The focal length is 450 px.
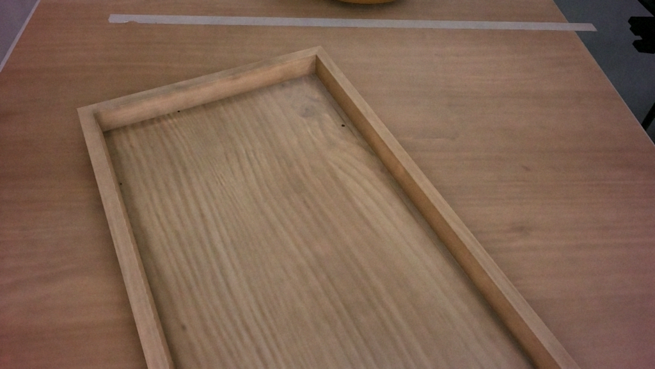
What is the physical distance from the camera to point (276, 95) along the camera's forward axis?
30.0 cm

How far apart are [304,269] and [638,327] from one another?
172 mm

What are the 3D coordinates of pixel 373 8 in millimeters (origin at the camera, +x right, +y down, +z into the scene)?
(40, -153, 393)

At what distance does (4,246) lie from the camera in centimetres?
23.1

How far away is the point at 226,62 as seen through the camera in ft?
1.09

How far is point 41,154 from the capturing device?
0.27 meters

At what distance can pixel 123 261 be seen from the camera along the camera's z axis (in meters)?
0.20

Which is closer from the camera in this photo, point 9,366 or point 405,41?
point 9,366

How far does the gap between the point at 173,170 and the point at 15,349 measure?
0.362 ft

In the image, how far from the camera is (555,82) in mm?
348

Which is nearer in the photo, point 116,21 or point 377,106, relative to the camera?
point 377,106

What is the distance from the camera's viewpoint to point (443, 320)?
0.701 ft

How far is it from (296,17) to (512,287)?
0.27 metres

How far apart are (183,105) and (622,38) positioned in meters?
1.02

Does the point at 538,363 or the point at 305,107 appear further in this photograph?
the point at 305,107

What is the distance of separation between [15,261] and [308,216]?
0.487ft

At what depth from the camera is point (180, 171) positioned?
25.5 cm

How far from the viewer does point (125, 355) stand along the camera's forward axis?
203 millimetres

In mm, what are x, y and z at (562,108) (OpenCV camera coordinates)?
(171, -55, 330)

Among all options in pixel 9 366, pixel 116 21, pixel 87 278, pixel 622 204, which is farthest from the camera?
pixel 116 21

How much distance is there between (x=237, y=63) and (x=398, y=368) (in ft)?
0.78

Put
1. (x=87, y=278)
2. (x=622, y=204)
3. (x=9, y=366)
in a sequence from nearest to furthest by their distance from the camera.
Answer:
1. (x=9, y=366)
2. (x=87, y=278)
3. (x=622, y=204)

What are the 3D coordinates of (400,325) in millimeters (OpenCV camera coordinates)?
(34, 65, 211)
